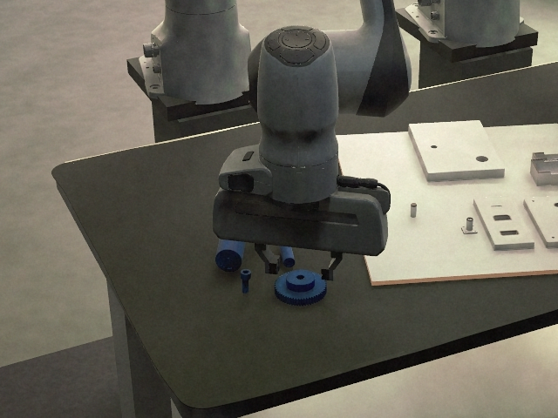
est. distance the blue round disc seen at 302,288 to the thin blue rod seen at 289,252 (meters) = 0.08
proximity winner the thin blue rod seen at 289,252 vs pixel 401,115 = thin blue rod seen at 289,252
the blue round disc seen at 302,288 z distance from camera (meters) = 1.39
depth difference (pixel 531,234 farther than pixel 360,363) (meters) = 0.21
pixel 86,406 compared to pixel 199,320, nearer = pixel 199,320
